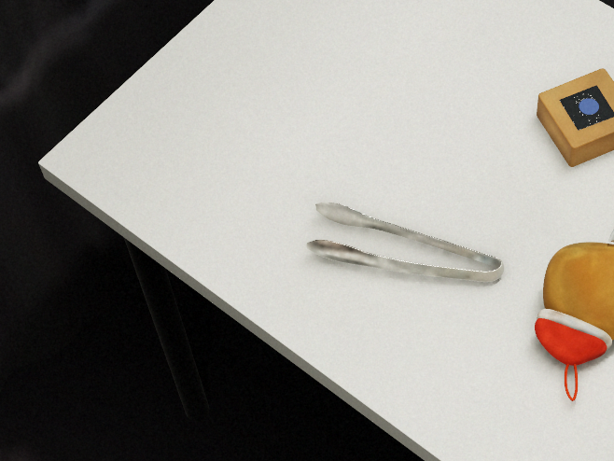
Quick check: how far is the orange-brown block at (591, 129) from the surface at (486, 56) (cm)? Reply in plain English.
Measured in 3D, the distance from the orange-brown block at (591, 129) to the surface at (486, 56) is 19 centimetres.
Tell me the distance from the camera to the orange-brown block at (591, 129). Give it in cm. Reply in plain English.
The orange-brown block at (591, 129) is at a depth of 170 centimetres.
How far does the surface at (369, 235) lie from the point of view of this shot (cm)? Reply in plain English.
The camera's distance to the surface at (369, 235) comes out to 170 centimetres.
